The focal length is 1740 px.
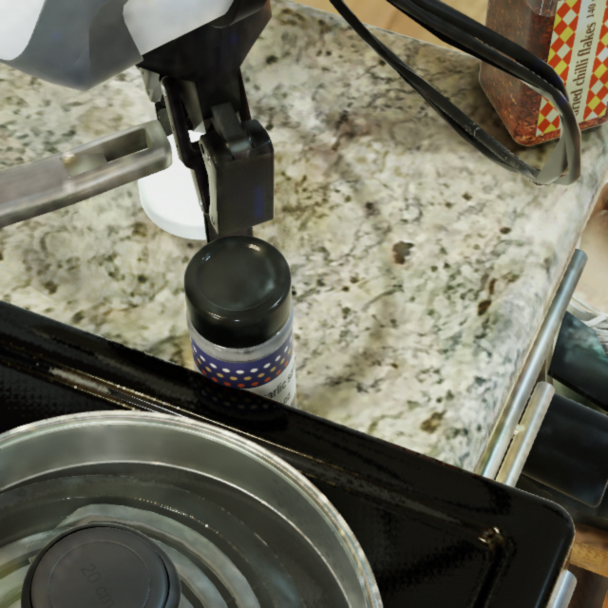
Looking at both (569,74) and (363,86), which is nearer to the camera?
(569,74)

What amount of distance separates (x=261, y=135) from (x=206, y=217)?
0.263 feet

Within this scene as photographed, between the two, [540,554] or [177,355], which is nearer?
[540,554]

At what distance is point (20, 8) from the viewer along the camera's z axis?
536 millimetres

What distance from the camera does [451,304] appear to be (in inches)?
33.18

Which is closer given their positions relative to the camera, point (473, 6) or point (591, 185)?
point (591, 185)

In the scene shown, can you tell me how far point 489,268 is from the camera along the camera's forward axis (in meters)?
0.856

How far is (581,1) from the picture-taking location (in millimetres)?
823

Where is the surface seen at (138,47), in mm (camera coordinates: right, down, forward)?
(-54, -83, 564)

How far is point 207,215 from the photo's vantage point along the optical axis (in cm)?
81.4

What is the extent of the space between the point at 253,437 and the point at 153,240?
17.2 cm

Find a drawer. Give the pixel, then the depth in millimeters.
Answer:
[523, 447], 1030 millimeters

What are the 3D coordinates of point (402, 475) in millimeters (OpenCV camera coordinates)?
(40, 70, 716)

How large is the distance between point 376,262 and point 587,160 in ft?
0.423

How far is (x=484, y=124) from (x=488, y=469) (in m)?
0.181

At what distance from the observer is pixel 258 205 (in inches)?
30.59

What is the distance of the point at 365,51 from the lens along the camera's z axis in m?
0.943

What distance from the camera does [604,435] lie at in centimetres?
116.1
